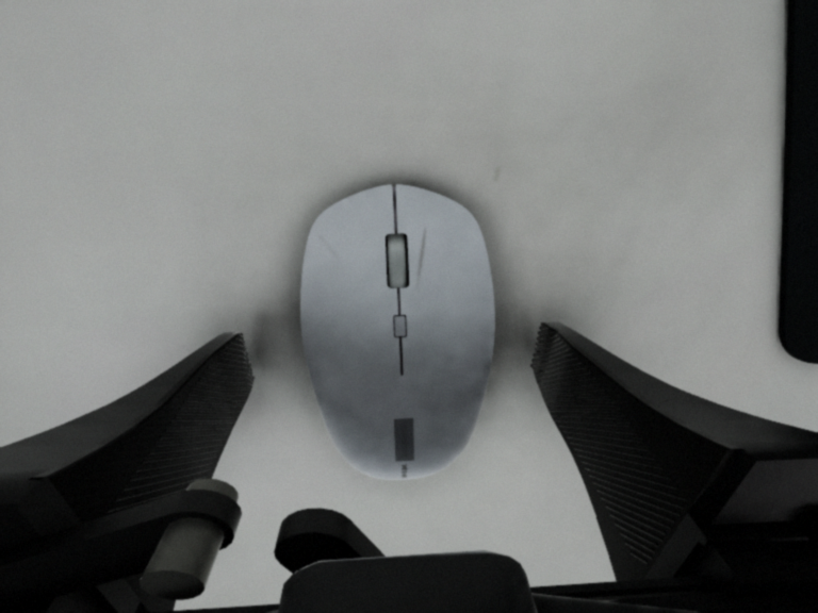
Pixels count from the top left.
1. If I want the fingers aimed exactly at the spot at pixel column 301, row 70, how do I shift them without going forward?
Left by 2.6 cm, up by 8.2 cm
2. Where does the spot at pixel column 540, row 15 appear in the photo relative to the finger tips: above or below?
Above
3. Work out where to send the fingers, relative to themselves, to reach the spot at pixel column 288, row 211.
Left by 3.5 cm, up by 4.2 cm, forward by 2.2 cm
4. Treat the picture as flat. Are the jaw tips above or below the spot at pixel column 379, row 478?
Above
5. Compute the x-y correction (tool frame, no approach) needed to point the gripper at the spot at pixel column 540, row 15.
Right by 4.7 cm, up by 9.7 cm
